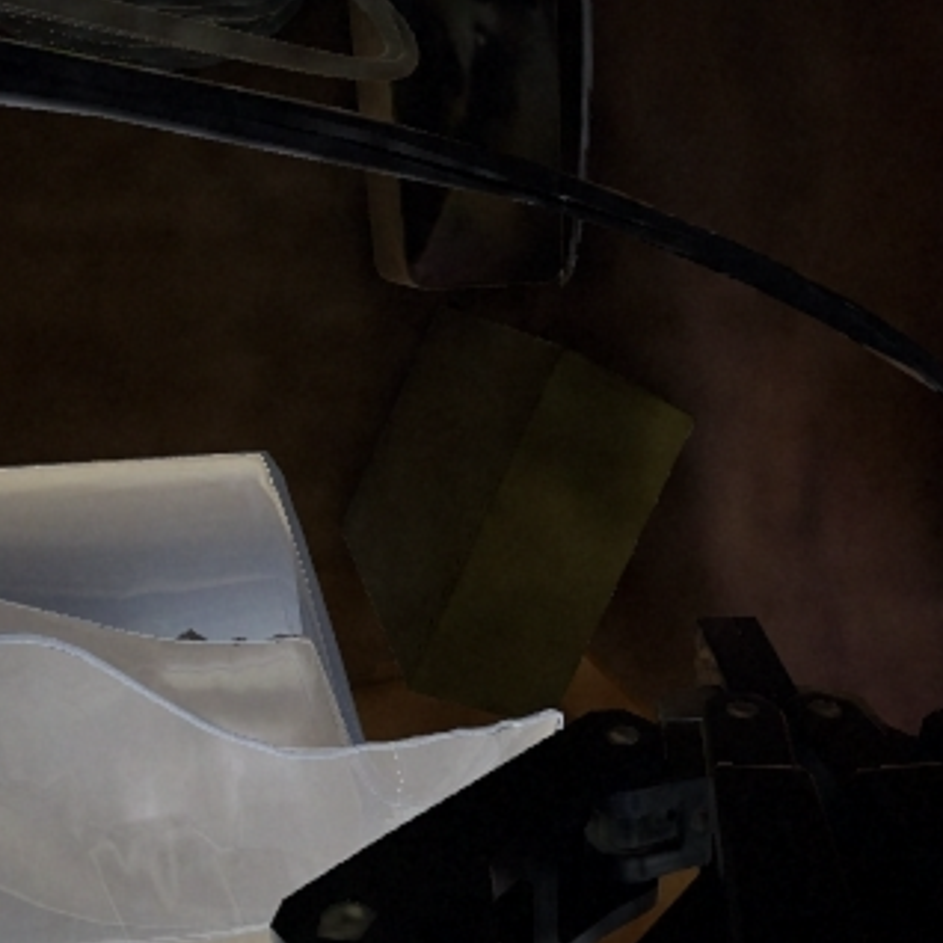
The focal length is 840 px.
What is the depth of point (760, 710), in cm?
12.3
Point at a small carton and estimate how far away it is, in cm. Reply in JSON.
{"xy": [517, 490], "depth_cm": 18.8}
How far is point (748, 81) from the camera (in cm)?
17.4
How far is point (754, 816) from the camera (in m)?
0.092
